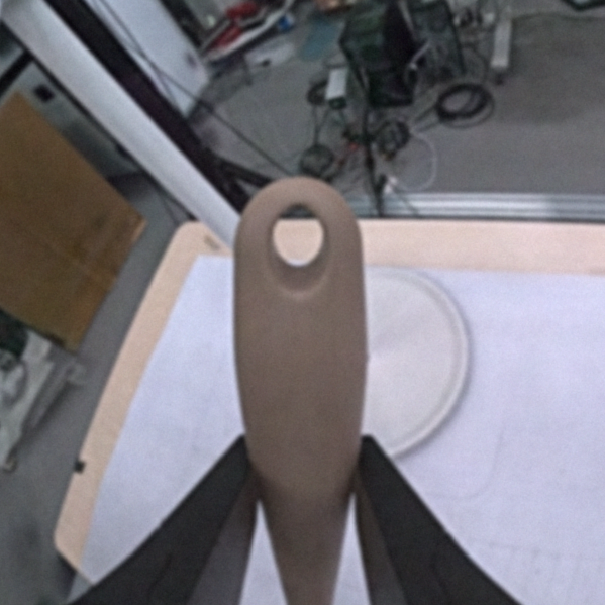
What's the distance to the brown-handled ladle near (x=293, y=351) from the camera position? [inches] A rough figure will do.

3 in

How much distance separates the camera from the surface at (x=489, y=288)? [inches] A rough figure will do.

16 in

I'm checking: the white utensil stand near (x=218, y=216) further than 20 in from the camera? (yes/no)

No

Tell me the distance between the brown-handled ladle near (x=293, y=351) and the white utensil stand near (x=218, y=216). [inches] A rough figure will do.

7 in

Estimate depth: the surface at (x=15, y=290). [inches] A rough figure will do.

60 in

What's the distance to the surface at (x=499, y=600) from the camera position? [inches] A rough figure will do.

2 in

